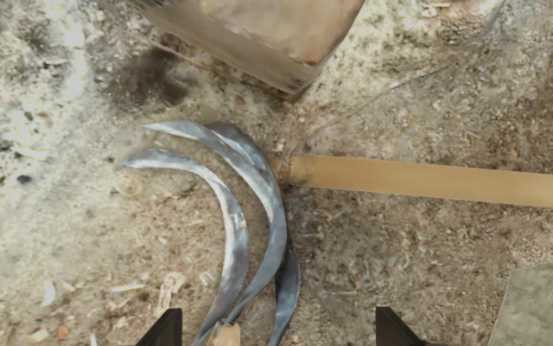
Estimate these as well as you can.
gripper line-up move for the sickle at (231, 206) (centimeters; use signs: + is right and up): [-6, +4]
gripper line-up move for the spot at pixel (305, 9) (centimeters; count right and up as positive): [+2, +18]
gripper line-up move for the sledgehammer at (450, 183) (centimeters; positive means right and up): [+20, +7]
